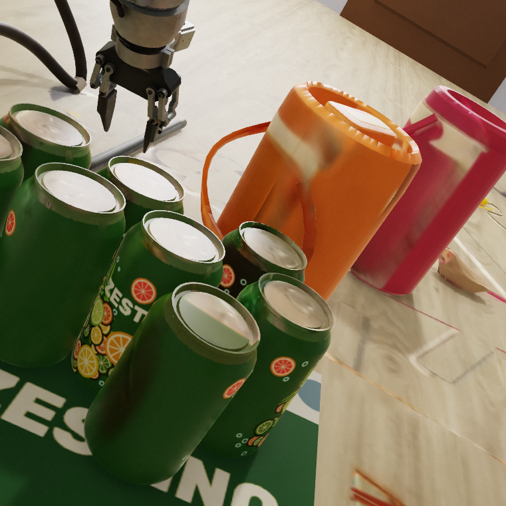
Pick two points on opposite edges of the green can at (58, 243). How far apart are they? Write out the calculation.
Real size ≈ 12.8 cm
Edge pixels: (13, 364), (86, 169)
Apparent size = √((86 - 13)² + (364 - 169)²) = 208 px
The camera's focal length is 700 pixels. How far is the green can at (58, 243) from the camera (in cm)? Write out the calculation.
Depth = focal length · real size / apparent size = 700 · 12.8 / 208 = 43.1 cm
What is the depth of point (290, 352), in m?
0.414
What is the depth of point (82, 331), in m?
0.454
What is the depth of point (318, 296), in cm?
45.6
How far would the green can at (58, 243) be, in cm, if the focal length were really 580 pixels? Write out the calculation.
Depth = focal length · real size / apparent size = 580 · 12.8 / 208 = 35.7 cm
